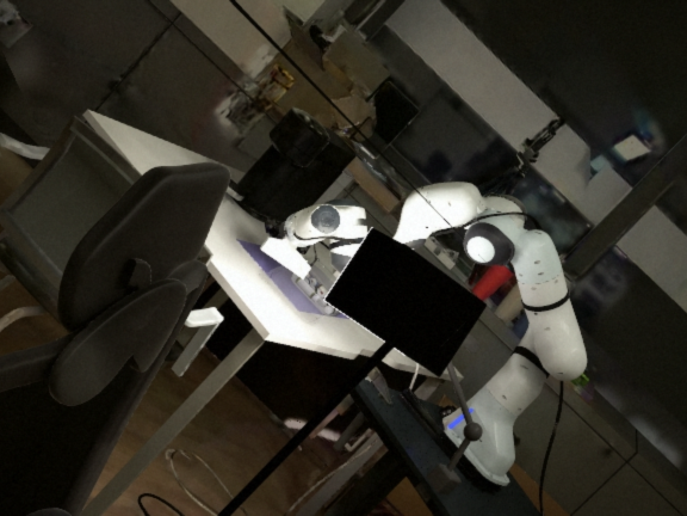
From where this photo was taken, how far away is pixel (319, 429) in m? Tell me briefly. Estimated at 3.75 m.
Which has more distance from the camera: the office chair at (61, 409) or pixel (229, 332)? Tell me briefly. I'd go with pixel (229, 332).
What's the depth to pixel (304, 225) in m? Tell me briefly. I'd estimate 3.73 m.
